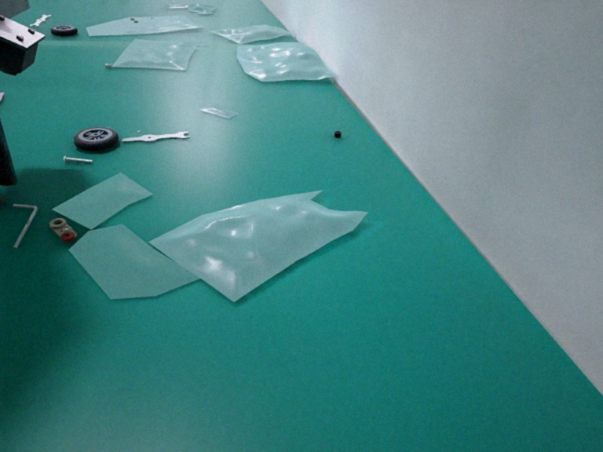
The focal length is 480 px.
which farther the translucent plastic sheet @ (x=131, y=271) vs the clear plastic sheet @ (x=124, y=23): clear plastic sheet
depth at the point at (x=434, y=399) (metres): 0.23
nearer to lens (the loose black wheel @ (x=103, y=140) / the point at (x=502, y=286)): point at (x=502, y=286)
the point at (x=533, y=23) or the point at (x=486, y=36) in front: point at (x=533, y=23)
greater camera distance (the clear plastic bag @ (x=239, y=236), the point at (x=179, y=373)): clear plastic bag @ (x=239, y=236)
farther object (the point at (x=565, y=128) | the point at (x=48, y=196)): point at (x=48, y=196)
